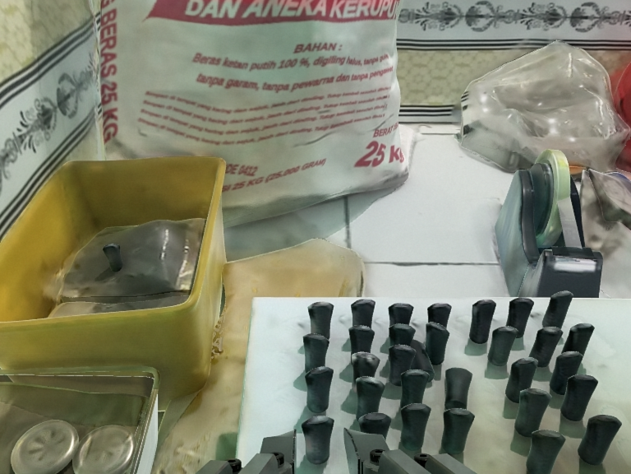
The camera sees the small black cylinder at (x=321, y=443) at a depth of 22.2 centimetres.
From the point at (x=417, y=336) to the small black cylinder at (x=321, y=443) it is 9.8 centimetres.
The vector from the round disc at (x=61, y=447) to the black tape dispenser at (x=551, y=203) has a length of 44.0 centimetres.
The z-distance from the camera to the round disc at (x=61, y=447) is 31.2 centimetres.
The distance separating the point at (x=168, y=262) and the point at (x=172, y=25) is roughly 20.7 centimetres.
